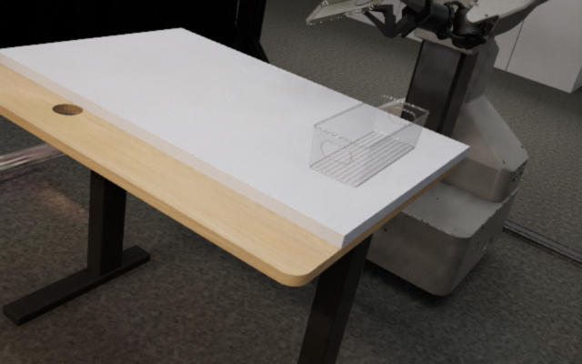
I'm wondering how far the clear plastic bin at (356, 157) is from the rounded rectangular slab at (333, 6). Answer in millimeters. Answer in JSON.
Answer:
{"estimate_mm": 367}
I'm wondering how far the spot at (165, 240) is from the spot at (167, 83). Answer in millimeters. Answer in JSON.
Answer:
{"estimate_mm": 652}
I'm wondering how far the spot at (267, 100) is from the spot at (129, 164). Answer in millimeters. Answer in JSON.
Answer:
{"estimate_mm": 372}
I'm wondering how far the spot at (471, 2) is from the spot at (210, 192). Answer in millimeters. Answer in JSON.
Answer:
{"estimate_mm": 708}
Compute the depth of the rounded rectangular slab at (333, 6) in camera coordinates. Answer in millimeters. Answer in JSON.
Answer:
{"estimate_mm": 1145}
